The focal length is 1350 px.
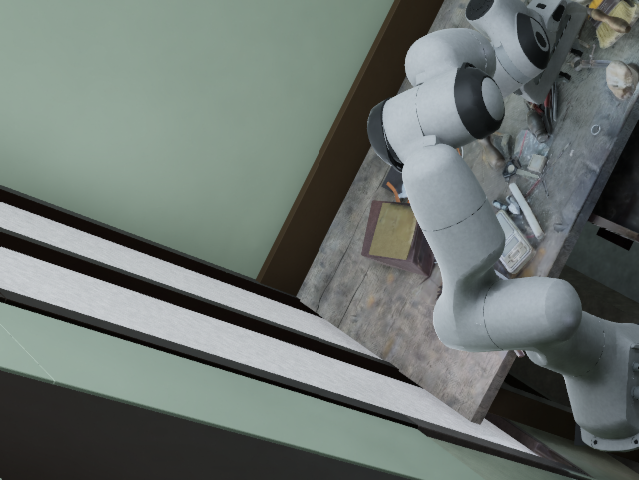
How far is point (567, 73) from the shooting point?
257.8 cm

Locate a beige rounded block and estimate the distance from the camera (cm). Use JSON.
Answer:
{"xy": [623, 79], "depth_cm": 248.6}

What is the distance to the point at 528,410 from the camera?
8.943ft

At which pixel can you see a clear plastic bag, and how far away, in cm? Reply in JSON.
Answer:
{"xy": [530, 144], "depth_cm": 263.1}

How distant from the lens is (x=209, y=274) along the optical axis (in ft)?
9.203

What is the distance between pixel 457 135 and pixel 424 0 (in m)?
0.946

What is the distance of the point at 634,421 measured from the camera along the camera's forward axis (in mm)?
2248

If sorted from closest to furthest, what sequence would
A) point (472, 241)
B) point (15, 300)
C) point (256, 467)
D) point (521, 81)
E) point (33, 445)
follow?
point (33, 445), point (256, 467), point (15, 300), point (472, 241), point (521, 81)

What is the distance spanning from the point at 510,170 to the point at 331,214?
484mm

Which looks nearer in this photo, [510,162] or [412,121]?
[412,121]

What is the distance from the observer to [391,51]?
2896 millimetres

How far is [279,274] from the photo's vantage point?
9.642 ft

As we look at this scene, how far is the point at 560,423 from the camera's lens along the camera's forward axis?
2.801 m

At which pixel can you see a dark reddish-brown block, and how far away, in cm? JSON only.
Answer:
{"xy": [422, 260], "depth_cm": 268.6}

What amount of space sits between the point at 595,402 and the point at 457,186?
49.9 cm

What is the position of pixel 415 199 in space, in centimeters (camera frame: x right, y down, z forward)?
(14.3, -6.0, 201.2)

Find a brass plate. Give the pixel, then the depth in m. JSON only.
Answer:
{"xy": [395, 228], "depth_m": 2.709}

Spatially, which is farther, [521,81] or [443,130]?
[521,81]

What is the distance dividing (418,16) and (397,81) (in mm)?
146

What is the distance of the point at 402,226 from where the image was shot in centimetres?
269.7

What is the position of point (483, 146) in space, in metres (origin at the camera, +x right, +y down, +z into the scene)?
(0.326, -0.185, 2.686)
